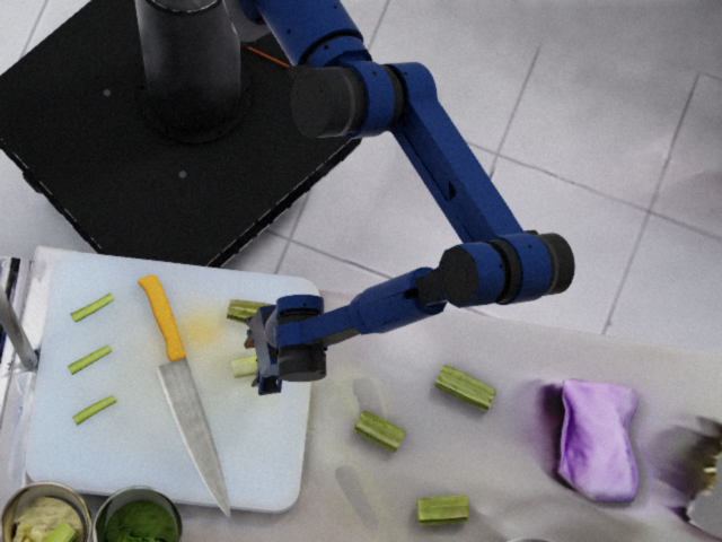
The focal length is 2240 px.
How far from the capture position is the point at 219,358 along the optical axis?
3.237 m

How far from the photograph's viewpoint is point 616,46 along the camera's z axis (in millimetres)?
4310

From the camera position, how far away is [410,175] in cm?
423.1

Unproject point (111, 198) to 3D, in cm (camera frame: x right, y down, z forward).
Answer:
(-42.4, -12.4, 380.1)

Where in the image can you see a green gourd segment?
(432, 514)

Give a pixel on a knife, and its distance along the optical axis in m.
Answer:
[174,370], 3.219 m

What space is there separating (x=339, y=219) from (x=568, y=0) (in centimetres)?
62.6

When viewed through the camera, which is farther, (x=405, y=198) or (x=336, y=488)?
(x=405, y=198)

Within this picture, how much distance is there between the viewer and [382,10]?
14.121 feet

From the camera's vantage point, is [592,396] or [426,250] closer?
[592,396]

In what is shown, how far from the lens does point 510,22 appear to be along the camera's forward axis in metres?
4.311

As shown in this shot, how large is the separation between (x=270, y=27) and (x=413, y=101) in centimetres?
21.2

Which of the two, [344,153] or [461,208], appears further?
[344,153]

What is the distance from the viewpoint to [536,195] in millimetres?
4233

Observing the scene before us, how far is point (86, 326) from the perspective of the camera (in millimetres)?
3238

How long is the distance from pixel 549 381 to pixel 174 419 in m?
0.552

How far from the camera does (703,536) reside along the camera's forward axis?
324.3 cm

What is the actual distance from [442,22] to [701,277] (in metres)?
0.694

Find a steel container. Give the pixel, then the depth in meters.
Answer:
(53, 491), 3.171 meters

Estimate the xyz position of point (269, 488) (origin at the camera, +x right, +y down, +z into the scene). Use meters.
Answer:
(-0.131, 0.310, 3.198)
